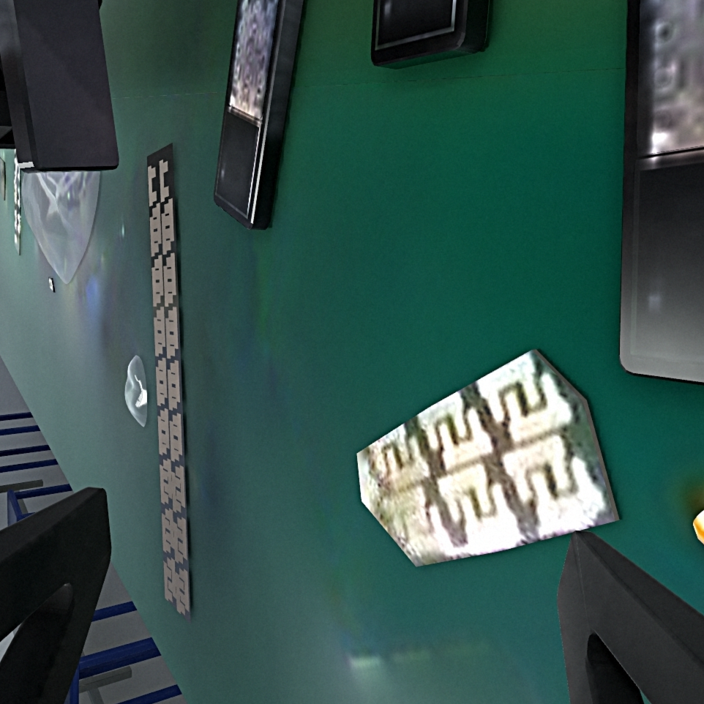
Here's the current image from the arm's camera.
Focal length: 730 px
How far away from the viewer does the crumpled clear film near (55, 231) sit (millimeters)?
717 millimeters.

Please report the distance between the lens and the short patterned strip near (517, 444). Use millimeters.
236 millimeters.

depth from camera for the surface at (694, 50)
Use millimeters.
166 millimeters.

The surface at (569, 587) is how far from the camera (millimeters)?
111 millimeters.

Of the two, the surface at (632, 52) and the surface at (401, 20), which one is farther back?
The surface at (401, 20).

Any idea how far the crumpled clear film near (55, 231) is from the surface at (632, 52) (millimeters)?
653 millimeters.

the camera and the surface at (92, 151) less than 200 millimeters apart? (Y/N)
N.

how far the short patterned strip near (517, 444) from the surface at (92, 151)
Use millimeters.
234 millimeters.

